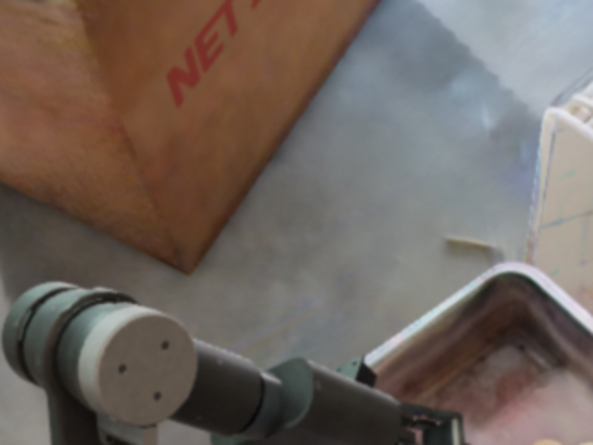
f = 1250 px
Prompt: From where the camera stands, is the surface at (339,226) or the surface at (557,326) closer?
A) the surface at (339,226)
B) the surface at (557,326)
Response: B

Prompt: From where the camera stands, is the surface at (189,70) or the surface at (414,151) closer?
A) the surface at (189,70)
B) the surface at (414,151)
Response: A

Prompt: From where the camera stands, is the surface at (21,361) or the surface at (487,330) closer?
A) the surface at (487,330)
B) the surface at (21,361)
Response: B

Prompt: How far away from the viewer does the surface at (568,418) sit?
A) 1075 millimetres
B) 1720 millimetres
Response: A

